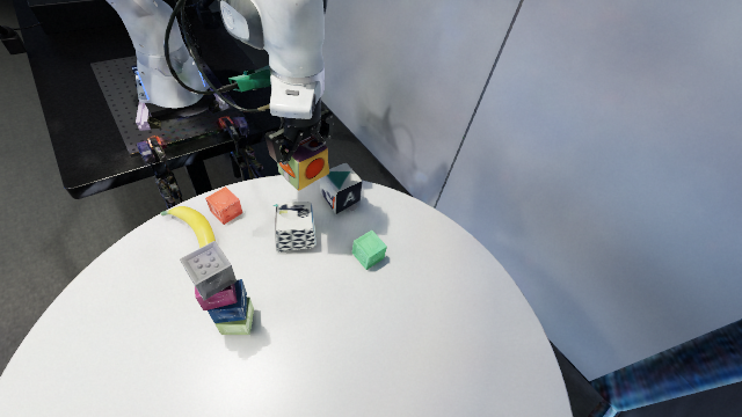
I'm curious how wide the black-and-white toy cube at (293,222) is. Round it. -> Roughly 8 centimeters
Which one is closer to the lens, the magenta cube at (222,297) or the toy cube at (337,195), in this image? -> The magenta cube
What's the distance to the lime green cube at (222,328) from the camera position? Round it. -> Roughly 64 centimeters
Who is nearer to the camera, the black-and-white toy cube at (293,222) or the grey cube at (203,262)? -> The grey cube
